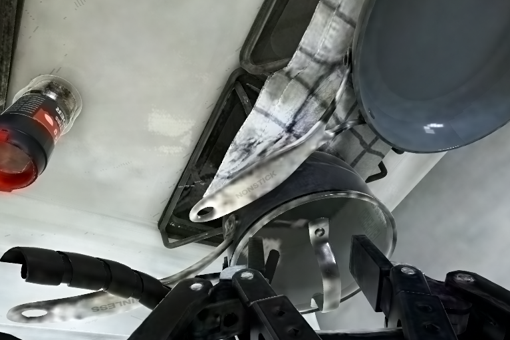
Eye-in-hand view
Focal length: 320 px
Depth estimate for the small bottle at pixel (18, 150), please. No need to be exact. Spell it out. Twenty centimetres
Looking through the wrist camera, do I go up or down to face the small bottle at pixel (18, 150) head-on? Up
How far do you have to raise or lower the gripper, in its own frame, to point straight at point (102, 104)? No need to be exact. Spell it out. Up eight centimetres
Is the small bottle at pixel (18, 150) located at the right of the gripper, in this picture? No
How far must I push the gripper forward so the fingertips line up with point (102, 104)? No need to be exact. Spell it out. Sixteen centimetres
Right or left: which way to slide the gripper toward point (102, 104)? Left
